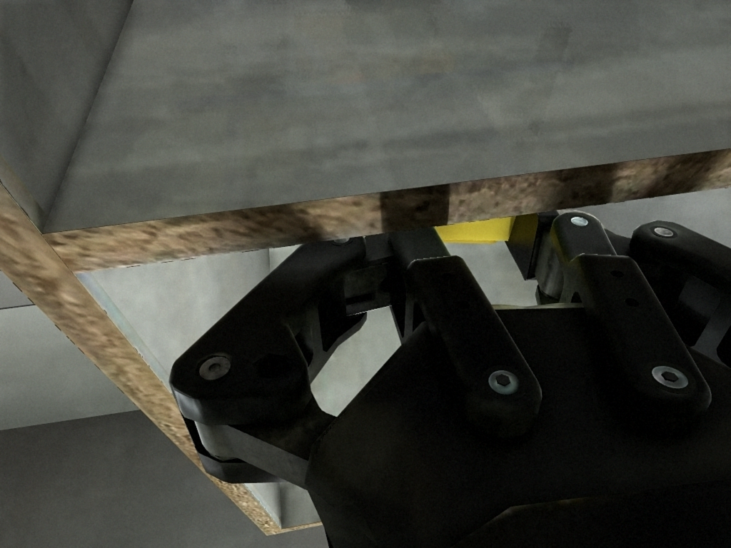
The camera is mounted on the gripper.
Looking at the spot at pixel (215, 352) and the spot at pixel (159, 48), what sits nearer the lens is the spot at pixel (215, 352).
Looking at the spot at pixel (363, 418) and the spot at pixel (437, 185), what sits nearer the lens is the spot at pixel (363, 418).
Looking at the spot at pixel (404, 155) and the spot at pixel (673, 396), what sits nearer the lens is the spot at pixel (673, 396).
